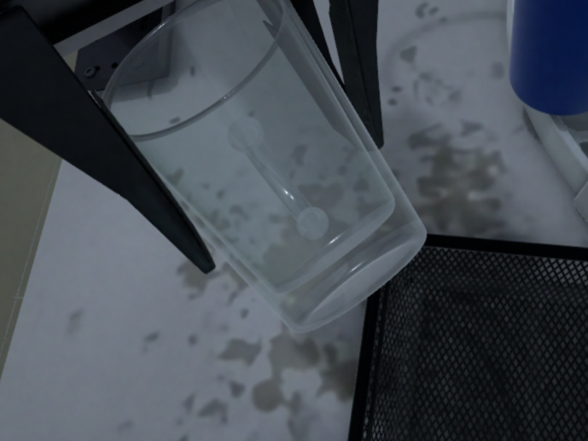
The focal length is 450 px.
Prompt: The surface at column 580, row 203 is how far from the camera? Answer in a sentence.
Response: In this image, the depth of the surface at column 580, row 203 is roughly 22.8 cm.

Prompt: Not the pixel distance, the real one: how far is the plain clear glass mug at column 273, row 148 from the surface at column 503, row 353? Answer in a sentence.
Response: Measured point to point, the plain clear glass mug at column 273, row 148 and the surface at column 503, row 353 are 17.4 cm apart.

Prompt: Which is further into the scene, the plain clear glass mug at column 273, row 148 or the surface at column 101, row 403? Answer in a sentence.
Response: Comparing the plain clear glass mug at column 273, row 148 with the surface at column 101, row 403, the object at greater depth is the surface at column 101, row 403.

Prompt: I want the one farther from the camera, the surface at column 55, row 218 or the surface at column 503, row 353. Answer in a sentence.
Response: In this photo, of the surface at column 55, row 218 and the surface at column 503, row 353, the more distant one is the surface at column 55, row 218.

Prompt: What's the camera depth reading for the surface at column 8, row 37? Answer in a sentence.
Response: The range from the camera to the surface at column 8, row 37 is 9.0 cm.

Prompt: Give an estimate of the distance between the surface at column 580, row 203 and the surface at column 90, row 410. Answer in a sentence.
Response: distance from the surface at column 580, row 203 to the surface at column 90, row 410 is roughly 30.0 cm

